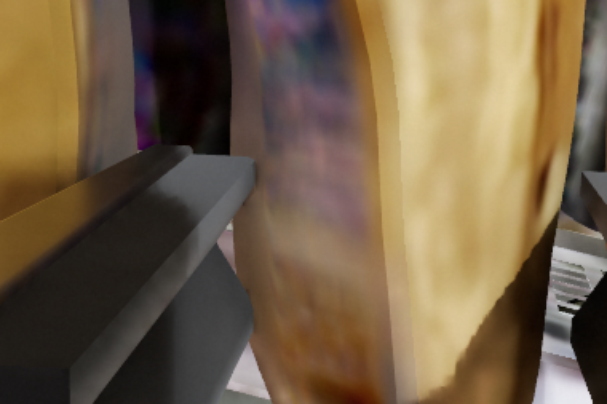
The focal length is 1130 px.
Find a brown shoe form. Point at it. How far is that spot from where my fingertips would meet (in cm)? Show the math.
Where the fingertips would meet: pixel (416, 249), depth ≈ 12.9 cm
Brown shoe form: pixel (403, 396), depth ≈ 10.7 cm
Ahead = object depth - fingertip depth = 10.7 - 12.9 = -2.2 cm
Right of the fingertips ≈ -0.1 cm
Down from the fingertips ≈ 1.2 cm
Straight-line distance = √(ahead² + right² + down²) = √((-2.2)² + (-0.1)² + 1.2²) = 2.5 cm
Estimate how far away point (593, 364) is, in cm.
11.4
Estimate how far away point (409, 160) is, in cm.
10.6
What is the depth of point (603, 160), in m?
0.27
